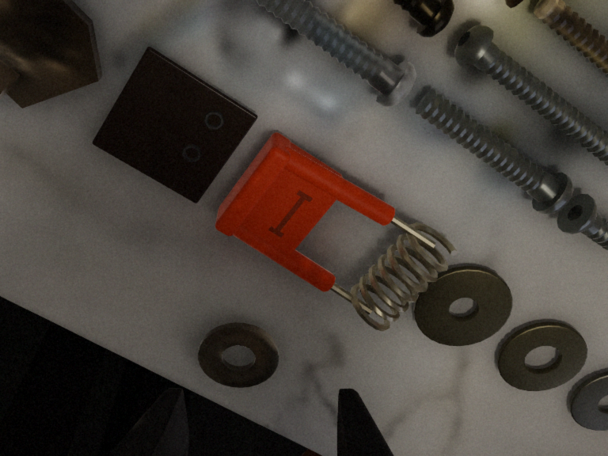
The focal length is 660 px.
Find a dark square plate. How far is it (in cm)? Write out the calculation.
Location: (180, 144)
Edge pixels: (120, 94), (225, 162)
Span in the image = sqrt((225 - 120)**2 + (162 - 94)**2) = 125 px
Real span ~ 2.2 cm
Depth = focal length * real span / span in the image = 660 * 2.2 / 125 = 11.6 cm
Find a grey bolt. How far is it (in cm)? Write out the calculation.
Location: (470, 136)
Edge pixels: (417, 106), (567, 203)
Span in the image = sqrt((567 - 417)**2 + (203 - 106)**2) = 179 px
Real span ~ 3.3 cm
Depth = focal length * real span / span in the image = 660 * 3.3 / 179 = 12.2 cm
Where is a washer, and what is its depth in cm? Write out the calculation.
Location: (233, 376)
Edge pixels: (197, 351), (278, 358)
Span in the image = sqrt((278 - 197)**2 + (358 - 351)**2) = 81 px
Real span ~ 1.8 cm
Depth = focal length * real span / span in the image = 660 * 1.8 / 81 = 14.7 cm
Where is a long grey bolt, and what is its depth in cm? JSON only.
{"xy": [537, 93], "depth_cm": 11.3}
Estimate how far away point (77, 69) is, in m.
0.113
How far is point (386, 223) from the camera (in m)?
0.125
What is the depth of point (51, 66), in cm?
11.3
